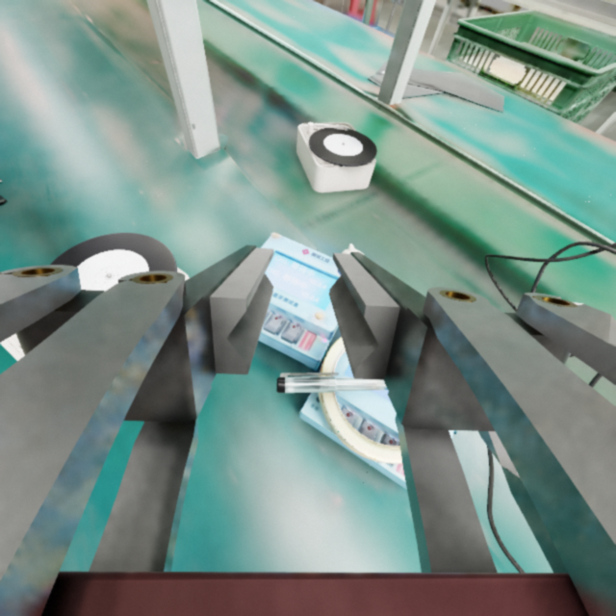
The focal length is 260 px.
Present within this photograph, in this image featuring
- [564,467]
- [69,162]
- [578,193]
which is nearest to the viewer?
[564,467]

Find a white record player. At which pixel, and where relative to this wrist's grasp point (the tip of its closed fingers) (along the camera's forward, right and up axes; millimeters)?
(334,145), offset (277, 42, 228)

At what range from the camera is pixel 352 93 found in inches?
24.20

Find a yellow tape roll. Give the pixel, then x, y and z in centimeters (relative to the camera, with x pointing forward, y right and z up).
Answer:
(348,430), at (16.7, 2.6, -7.9)

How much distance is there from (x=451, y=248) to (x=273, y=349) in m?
0.297

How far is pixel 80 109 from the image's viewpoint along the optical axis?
43.7 cm

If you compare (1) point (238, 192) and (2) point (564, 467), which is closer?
(2) point (564, 467)

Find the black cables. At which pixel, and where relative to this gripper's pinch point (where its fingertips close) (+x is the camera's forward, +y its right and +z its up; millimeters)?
(534, 287), offset (108, 196, 2)

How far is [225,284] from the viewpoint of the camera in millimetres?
62

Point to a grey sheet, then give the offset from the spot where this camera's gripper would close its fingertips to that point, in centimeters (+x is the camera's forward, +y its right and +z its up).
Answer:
(424, 80), offset (55.4, 30.2, 56.8)

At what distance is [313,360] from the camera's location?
0.731 ft

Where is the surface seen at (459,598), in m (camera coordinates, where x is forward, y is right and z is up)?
(0.014, 0.008, -0.015)

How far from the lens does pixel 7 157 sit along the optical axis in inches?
14.10

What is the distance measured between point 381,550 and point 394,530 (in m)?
0.015

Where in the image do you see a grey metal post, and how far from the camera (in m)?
(194,118), 0.357 m

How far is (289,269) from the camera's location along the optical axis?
9.82 inches

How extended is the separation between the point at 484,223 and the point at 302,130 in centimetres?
32.5

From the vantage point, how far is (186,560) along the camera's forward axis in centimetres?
17.2

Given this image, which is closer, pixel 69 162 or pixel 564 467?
pixel 564 467

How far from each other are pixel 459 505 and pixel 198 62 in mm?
454

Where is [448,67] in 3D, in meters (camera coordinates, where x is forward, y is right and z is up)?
(0.751, 0.403, 0.691)

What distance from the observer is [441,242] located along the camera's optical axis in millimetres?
380
